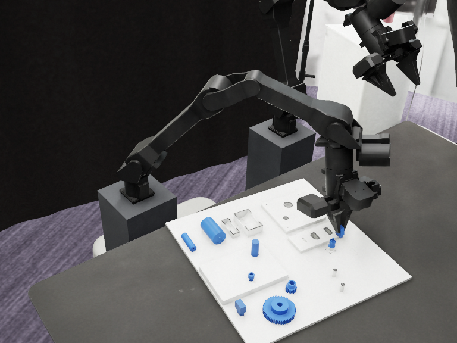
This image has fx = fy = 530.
Planning a pinch grasp on the large blue round gear seen at (279, 314): how wide is it?
Answer: 62mm.
Which one is closer up, the large blue round gear seen at (279, 314) or the thick blue cylinder seen at (206, 227)?
Answer: The large blue round gear.
Distance of the large blue round gear seen at (279, 314) relative to the thick blue cylinder seen at (206, 227)?
Answer: 265mm.
